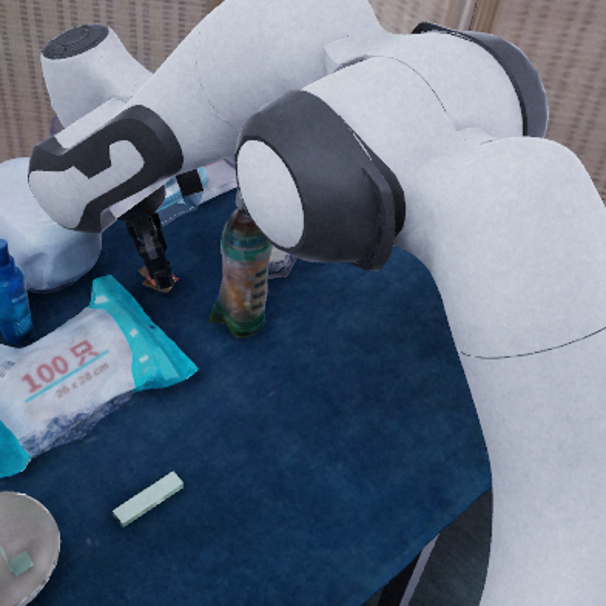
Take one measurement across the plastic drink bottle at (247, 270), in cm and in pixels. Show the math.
True span ≈ 5.4 cm
Edge pixels: (222, 267), (268, 274)
Span in the image = √((268 − 222)² + (274 − 267)²) = 47 px
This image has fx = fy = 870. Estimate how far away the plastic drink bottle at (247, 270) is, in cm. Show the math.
Distance from the camera = focal length × true span / span in the image = 870 × 5.4 / 47 = 100.0 cm
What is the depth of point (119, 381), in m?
0.995
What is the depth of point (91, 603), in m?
0.848
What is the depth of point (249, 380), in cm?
106.5
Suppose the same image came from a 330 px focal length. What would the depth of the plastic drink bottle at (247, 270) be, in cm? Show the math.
Distance from the camera = focal length × true span / span in the image = 330 × 5.4 / 47 = 37.9 cm
